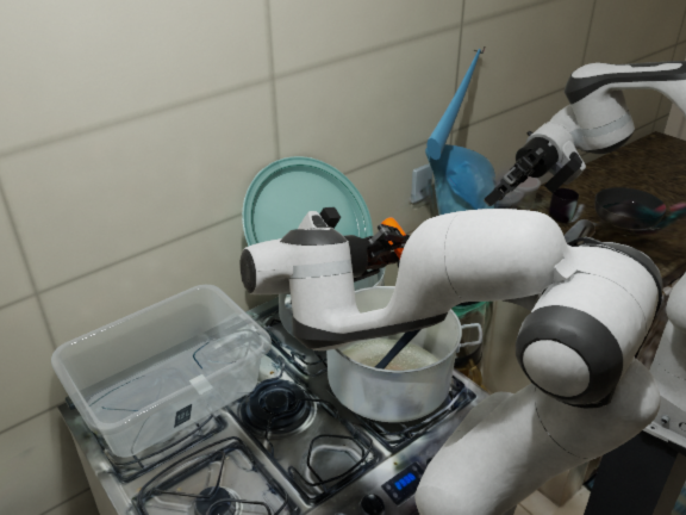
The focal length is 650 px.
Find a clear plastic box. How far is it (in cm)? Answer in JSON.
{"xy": [199, 320], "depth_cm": 153.6}
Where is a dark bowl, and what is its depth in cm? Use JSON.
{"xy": [618, 204], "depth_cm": 216.5}
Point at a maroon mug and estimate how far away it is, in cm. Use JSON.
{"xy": [567, 200], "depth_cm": 203.8}
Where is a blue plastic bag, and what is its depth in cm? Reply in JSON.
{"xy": [461, 177], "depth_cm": 172.9}
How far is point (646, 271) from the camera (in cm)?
71.1
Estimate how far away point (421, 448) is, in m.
1.30
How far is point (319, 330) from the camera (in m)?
0.93
